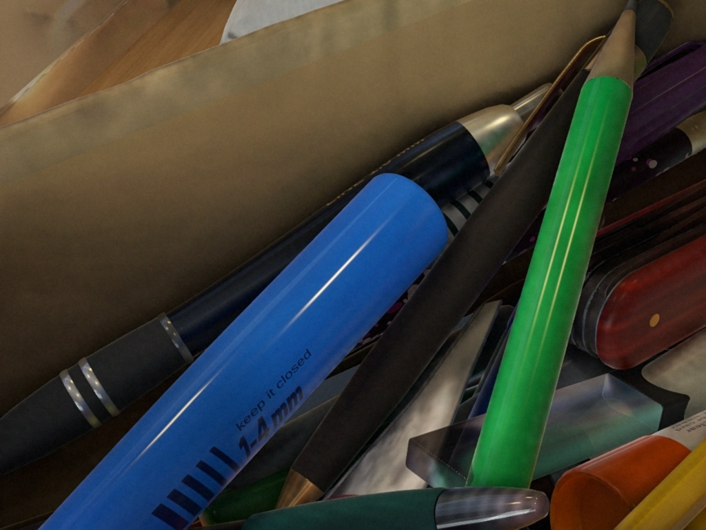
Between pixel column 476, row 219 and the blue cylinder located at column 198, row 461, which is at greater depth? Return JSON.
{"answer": "pixel column 476, row 219"}
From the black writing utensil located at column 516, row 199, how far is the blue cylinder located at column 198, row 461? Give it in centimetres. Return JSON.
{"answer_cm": 8}
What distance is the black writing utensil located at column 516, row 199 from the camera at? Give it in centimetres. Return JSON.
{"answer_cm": 23}
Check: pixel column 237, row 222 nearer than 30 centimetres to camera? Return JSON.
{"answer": true}
